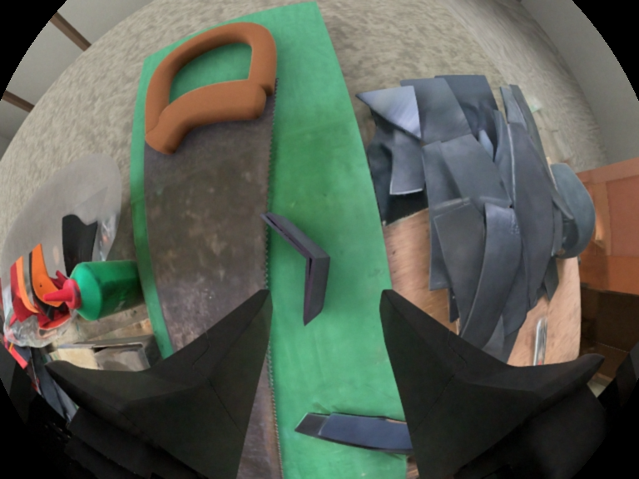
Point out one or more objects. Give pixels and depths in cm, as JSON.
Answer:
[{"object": "rusty hand saw", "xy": [208, 219], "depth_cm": 18.2}, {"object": "black rubber strip", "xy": [316, 279], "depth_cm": 15.5}, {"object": "green plastic bottle", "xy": [111, 278], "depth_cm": 15.4}, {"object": "dark grey strip", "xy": [504, 271], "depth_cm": 13.9}]

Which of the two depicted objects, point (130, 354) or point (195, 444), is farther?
point (130, 354)

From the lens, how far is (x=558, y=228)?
0.556 feet

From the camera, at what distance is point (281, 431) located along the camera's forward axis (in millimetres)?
181

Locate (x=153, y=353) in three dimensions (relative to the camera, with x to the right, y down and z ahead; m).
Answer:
(-0.157, 0.108, 0.172)

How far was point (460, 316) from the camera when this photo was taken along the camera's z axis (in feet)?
0.550

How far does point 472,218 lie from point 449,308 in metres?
0.088

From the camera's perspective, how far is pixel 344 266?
0.614 feet

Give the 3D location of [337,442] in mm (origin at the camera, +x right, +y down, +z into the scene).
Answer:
(18, 202, 178)

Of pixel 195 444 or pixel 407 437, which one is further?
pixel 407 437

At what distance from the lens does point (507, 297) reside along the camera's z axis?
0.145m

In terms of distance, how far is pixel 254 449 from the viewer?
176mm

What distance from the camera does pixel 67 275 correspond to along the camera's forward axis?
0.634 feet

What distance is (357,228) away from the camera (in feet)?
0.618

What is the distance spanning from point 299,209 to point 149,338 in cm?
18.8

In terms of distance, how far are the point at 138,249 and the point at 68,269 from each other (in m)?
0.164

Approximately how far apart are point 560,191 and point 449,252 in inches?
8.29

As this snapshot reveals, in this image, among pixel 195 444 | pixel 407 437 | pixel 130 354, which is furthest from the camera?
pixel 407 437
